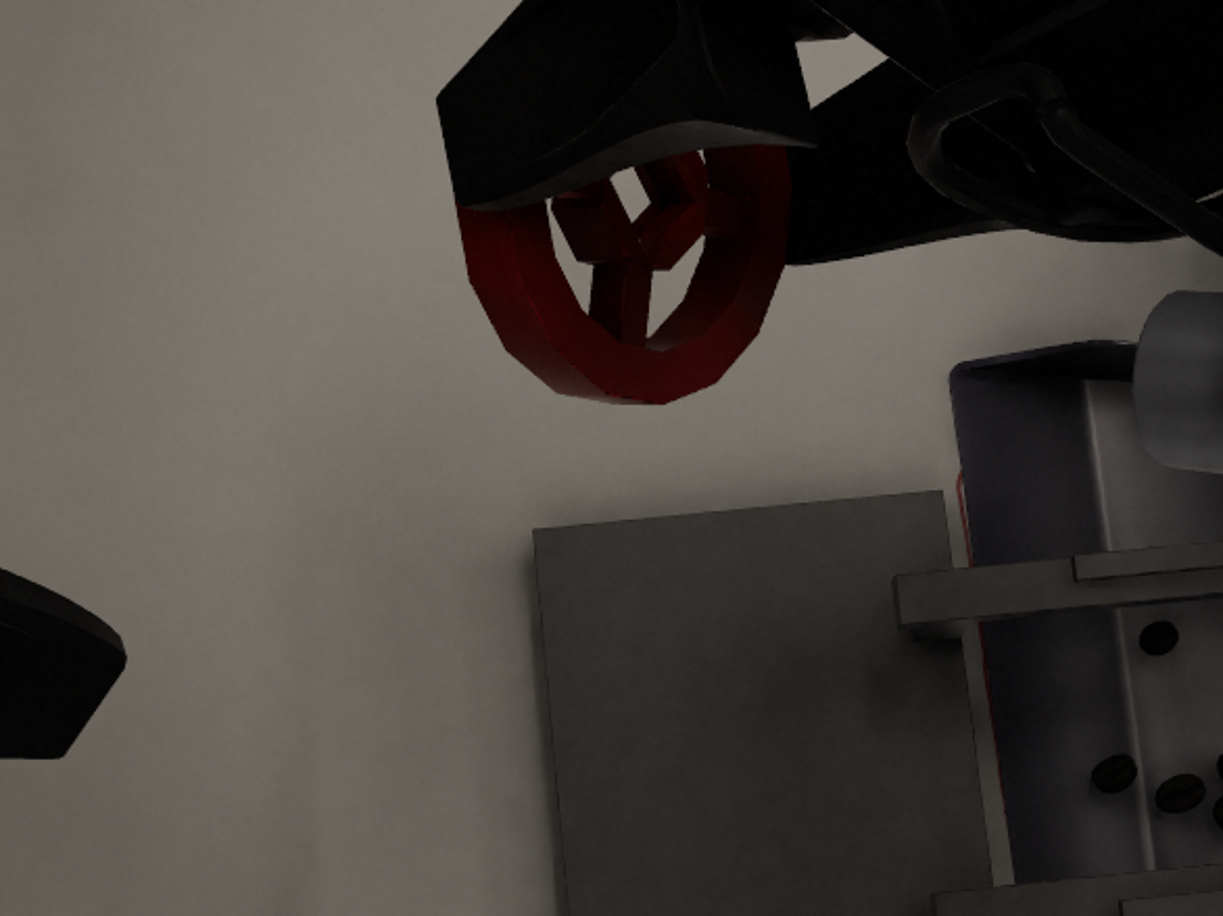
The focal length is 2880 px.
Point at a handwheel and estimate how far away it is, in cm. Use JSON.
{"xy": [506, 238], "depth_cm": 46.5}
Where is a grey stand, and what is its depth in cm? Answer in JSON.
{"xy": [844, 768], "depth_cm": 66.9}
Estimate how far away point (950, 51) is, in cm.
40.7
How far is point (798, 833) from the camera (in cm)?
66.5
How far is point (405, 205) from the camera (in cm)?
71.4
